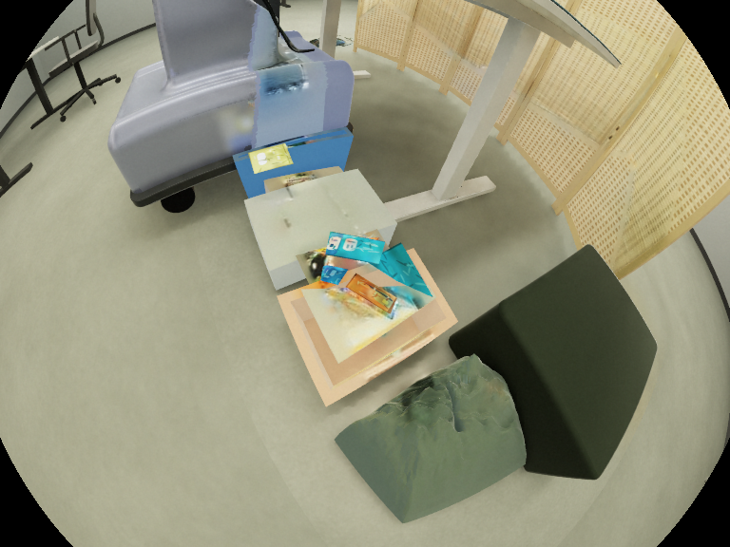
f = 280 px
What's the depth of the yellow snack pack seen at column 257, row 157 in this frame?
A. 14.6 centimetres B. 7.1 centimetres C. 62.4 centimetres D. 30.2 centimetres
C.
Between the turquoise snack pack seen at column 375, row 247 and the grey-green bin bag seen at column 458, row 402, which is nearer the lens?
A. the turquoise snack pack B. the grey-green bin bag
B.
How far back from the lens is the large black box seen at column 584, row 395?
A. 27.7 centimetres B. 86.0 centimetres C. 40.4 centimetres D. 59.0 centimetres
C.
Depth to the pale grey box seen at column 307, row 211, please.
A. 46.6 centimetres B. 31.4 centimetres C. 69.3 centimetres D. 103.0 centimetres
C.
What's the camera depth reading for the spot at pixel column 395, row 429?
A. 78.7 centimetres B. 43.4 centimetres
B.
